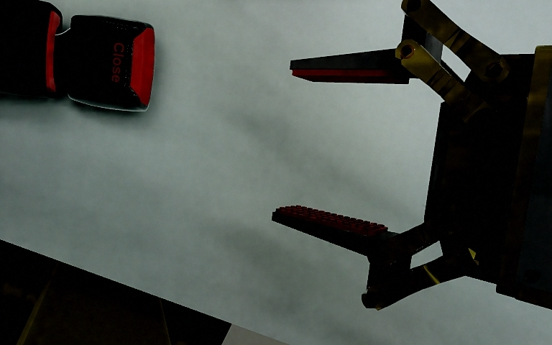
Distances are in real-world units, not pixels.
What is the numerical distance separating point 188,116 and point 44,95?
0.086 metres

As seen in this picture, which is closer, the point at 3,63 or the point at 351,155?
the point at 3,63

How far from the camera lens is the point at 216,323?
2.622ft

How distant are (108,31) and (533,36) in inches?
13.70

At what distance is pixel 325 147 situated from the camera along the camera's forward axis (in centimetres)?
32.5

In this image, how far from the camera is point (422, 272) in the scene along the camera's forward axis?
0.597 ft

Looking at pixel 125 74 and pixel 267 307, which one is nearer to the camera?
pixel 125 74

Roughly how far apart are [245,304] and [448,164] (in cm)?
19.4

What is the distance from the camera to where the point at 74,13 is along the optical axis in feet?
0.856

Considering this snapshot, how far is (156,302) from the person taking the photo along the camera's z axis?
55.9cm

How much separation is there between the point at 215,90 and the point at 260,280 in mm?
140

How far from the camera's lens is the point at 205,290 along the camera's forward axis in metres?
0.307

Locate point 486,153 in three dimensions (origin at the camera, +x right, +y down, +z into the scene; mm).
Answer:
(82, -7, 171)

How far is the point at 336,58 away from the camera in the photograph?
212 mm

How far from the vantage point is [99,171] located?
0.903 feet

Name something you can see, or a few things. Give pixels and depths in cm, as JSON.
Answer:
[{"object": "black seat belt extender", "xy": [126, 52], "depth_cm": 24.5}]

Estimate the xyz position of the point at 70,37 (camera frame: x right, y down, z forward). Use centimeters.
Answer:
(-11.3, -7.4, 24.1)

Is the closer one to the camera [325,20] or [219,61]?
[219,61]
